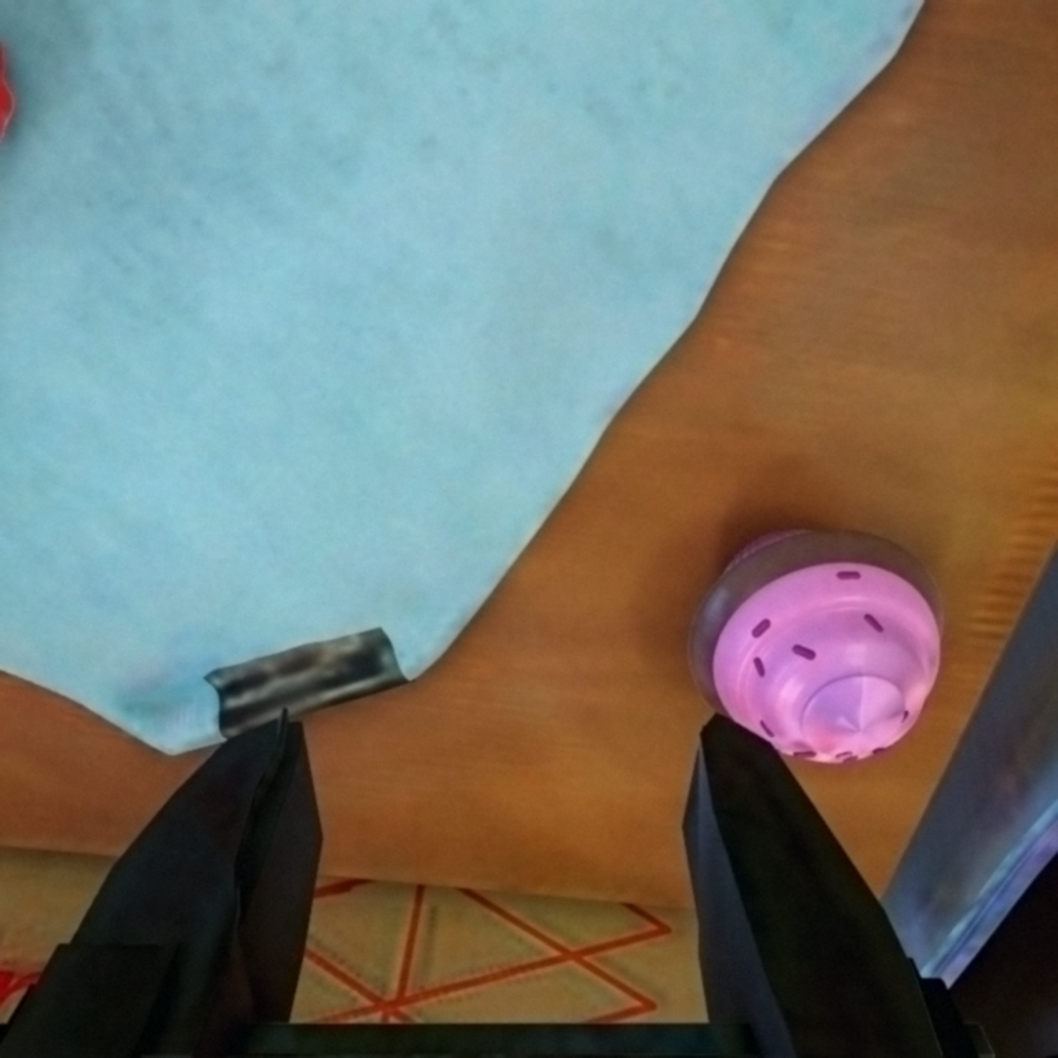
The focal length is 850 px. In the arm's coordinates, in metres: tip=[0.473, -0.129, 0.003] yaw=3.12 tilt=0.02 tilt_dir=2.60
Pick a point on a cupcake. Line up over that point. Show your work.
Cupcake: pixel (831, 648)
Where the gripper would land: (504, 523)
Gap right in the picture ≈ 0.061 m
Gap up in the picture ≈ -0.005 m
Picture right, in the arm's axes = (cos(yaw), sin(yaw)) = (cos(3.12), sin(3.12)) = (-1.000, 0.022)
Picture up, in the arm's axes = (-sin(yaw), cos(yaw)) = (-0.022, -1.000)
Move = gap right · picture right + gap up · picture up = 0.061 · (-1.000, 0.022) + (-0.005) · (-0.022, -1.000) = (-0.061, 0.006) m
Target = tip + move = (0.473, -0.129) + (-0.061, 0.006) = (0.412, -0.123) m
Length of the move = √((-0.061)² + 0.006²) = 0.061 m
Lined up already (within 0.02 m)? 0.061 ≥ 0.02, so no
